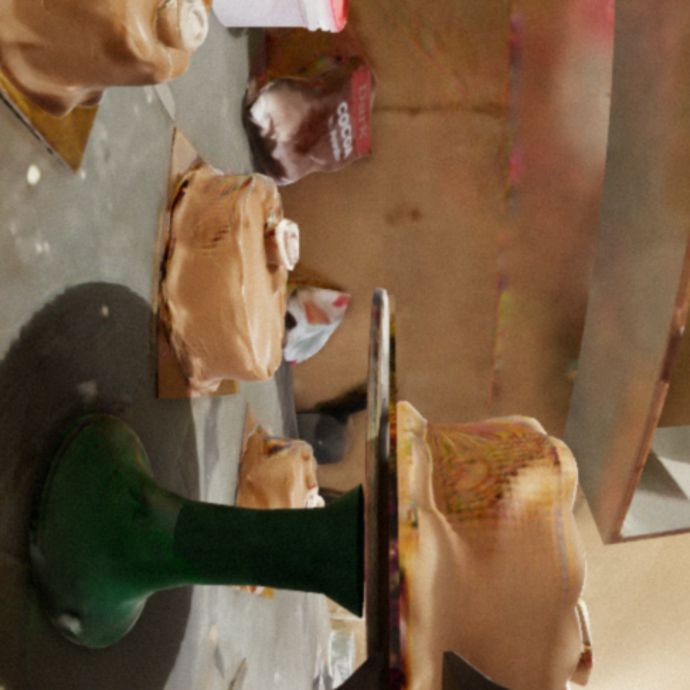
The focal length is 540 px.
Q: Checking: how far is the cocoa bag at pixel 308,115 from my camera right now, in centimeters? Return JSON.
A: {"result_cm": 58.0}
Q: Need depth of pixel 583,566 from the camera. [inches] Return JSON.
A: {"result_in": 5.6}
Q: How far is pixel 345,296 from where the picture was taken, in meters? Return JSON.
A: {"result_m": 0.843}
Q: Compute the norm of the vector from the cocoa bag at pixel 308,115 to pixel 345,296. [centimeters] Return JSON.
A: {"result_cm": 32.7}
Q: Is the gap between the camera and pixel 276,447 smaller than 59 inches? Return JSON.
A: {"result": true}
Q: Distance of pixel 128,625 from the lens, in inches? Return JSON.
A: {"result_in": 11.0}
